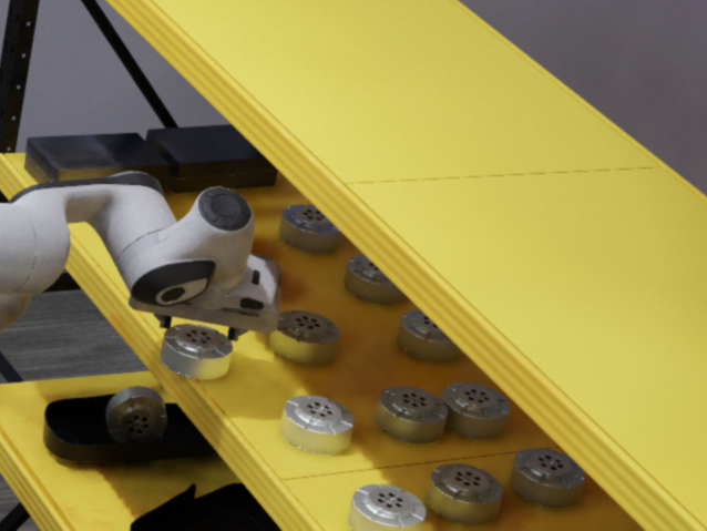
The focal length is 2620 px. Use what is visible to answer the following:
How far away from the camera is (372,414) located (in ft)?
11.436

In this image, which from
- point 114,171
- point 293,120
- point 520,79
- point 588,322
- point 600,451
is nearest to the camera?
point 600,451

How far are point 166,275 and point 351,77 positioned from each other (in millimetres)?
374

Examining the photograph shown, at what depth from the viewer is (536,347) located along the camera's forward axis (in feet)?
9.279

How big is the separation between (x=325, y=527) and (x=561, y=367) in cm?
53.0

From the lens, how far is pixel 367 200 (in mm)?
3081

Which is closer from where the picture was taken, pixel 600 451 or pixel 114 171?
pixel 600 451

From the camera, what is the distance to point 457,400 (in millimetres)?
3491

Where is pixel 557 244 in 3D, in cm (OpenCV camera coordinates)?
(24.0, -2.5, 307.7)

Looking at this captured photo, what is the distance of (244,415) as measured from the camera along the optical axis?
3.415m

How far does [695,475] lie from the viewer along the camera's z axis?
2.646m

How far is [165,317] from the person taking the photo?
11.543 ft

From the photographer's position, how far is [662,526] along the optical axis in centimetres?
259.9

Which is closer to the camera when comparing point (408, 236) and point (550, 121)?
point (408, 236)

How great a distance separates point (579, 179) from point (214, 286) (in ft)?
1.610

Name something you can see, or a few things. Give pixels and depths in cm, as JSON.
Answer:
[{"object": "motor", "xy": [206, 348], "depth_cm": 347.4}]

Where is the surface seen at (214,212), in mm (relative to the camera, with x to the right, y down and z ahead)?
(-174, -67, 3282)

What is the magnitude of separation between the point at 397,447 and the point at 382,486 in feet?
0.548
